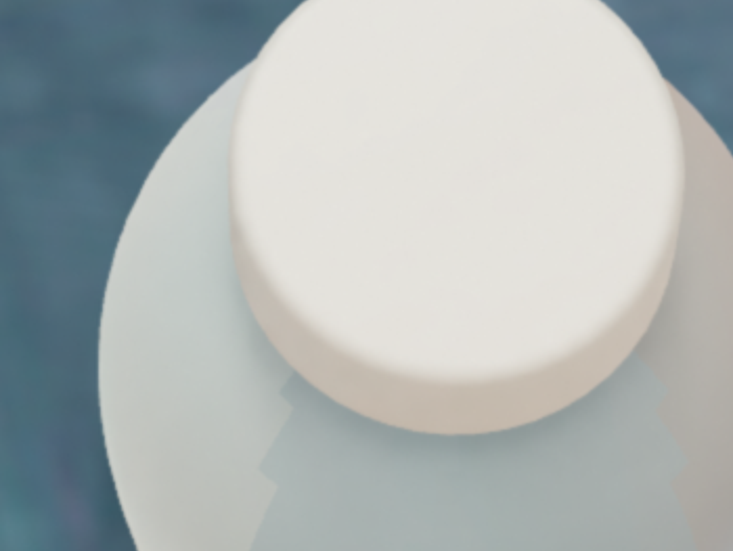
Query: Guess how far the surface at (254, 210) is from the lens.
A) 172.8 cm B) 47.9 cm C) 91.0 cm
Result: B) 47.9 cm
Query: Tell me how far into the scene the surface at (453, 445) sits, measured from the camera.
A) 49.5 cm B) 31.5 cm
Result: A) 49.5 cm
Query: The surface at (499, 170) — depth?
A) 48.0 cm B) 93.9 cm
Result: A) 48.0 cm
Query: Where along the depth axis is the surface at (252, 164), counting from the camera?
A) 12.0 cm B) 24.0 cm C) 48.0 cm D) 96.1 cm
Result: C) 48.0 cm
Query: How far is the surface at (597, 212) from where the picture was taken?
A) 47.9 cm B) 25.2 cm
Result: A) 47.9 cm
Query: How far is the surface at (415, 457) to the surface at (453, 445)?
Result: 0.4 cm.
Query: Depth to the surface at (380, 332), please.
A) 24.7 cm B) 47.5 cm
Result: B) 47.5 cm
